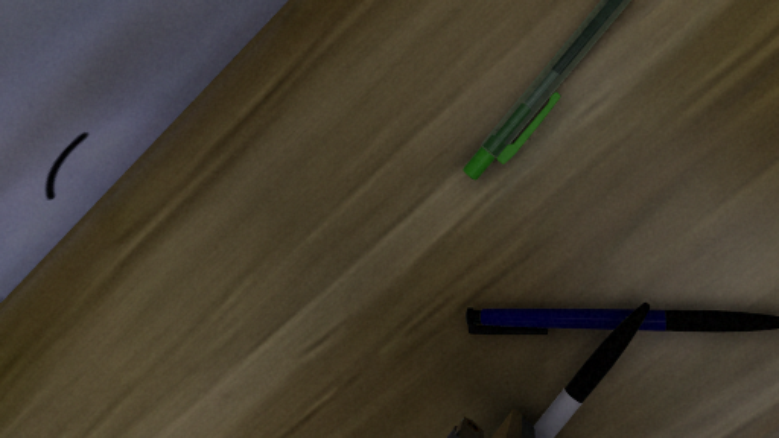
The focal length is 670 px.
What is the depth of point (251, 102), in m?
0.371
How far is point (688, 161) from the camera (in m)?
0.304
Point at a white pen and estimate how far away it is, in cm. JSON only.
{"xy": [562, 408], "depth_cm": 29.4}
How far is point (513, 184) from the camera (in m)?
0.328
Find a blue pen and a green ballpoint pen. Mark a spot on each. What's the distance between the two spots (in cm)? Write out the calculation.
Blue pen: pixel (533, 324), depth ≈ 31.9 cm
Green ballpoint pen: pixel (501, 134), depth ≈ 31.9 cm
Gap across the image ≈ 9.2 cm
Depth gap = 31.9 − 31.9 = 0.0 cm
Distance = √(gap across the image² + depth gap²) = √(9.2² + 0.0²) = 9.2 cm
